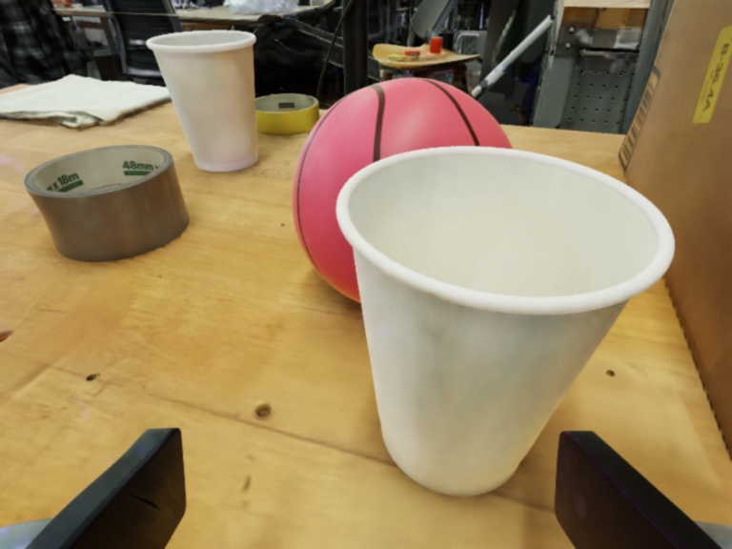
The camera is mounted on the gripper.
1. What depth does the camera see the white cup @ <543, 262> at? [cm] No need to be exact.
16 centimeters
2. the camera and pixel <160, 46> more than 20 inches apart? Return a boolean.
False
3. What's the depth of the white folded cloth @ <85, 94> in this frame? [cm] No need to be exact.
57 centimeters
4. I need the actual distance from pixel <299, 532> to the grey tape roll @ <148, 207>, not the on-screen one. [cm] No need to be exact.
22 centimeters
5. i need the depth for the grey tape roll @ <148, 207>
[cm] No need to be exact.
28 centimeters
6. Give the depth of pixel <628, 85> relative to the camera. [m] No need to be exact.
0.93 meters
